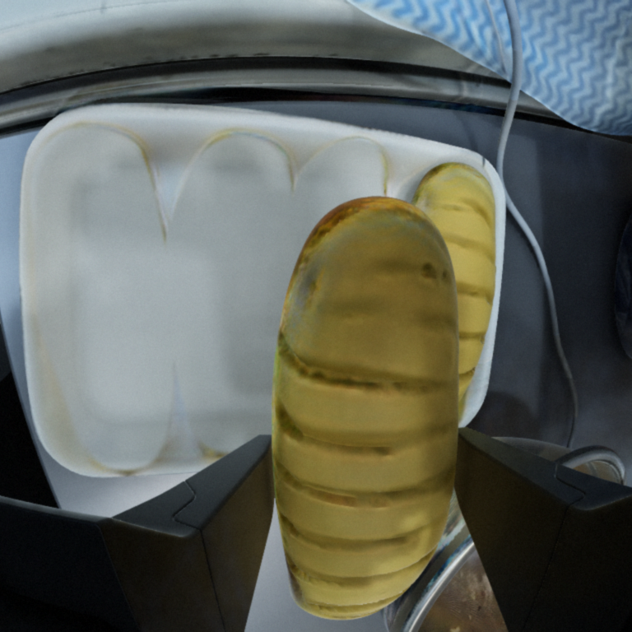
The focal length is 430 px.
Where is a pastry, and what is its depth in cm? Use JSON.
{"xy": [329, 383], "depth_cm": 8.1}
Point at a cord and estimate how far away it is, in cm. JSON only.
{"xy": [515, 34], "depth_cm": 11.9}
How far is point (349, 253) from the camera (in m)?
0.08
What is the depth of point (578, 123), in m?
0.17
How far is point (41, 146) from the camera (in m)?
0.13
